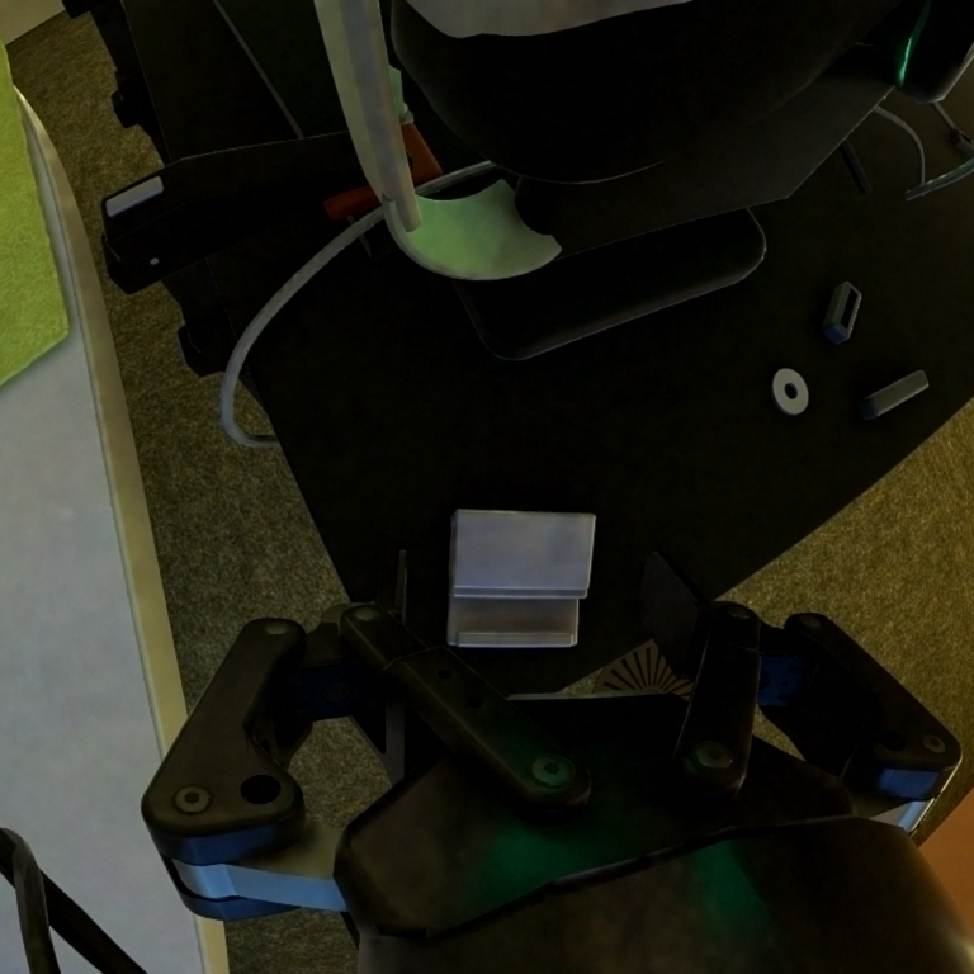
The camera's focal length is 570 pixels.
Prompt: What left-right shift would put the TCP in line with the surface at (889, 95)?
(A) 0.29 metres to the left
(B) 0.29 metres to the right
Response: B

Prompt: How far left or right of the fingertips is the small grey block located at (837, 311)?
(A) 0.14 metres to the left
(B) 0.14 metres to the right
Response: B

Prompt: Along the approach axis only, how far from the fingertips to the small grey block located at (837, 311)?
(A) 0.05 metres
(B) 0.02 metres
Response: A

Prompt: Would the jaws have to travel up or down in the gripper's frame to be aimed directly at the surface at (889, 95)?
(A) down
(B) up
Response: B

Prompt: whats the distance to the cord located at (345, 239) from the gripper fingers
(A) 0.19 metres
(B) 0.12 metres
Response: B

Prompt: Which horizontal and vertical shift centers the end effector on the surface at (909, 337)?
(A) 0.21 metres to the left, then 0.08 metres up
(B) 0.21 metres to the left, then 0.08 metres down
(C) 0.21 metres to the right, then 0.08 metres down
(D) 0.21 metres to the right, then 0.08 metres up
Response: D

